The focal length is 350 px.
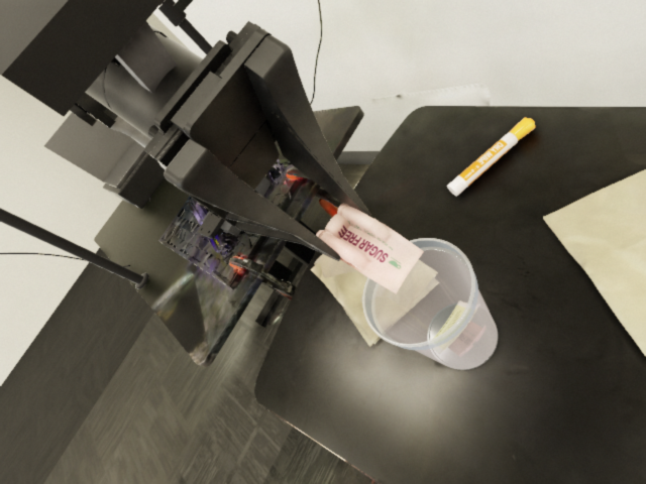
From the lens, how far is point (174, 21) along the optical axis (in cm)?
83.3

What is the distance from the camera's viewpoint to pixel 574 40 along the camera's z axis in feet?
3.22

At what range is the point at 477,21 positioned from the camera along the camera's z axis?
1.07 metres

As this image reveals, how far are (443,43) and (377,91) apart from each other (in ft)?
1.36

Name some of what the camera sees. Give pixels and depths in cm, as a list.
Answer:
- clear plastic cup (418,306): 35.4 cm
- marker (508,139): 41.7 cm
- pink packet (356,231): 24.1 cm

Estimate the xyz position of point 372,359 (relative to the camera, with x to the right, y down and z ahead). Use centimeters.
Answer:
(5.6, 13.1, 39.4)

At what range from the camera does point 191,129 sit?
0.16 metres

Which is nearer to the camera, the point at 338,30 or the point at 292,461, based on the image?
the point at 338,30

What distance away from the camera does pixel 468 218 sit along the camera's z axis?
41.3cm

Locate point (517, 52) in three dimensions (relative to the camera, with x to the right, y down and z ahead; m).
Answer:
(0.602, -0.586, 1.095)

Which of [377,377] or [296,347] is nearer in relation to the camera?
[377,377]

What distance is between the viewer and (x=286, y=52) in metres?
0.16

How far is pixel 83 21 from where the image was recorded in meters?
0.12

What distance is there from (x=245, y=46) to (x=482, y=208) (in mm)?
336

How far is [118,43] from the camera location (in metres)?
0.14

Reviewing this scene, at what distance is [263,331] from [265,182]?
1.43 m

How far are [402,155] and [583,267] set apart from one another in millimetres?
298

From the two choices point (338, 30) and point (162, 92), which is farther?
point (338, 30)
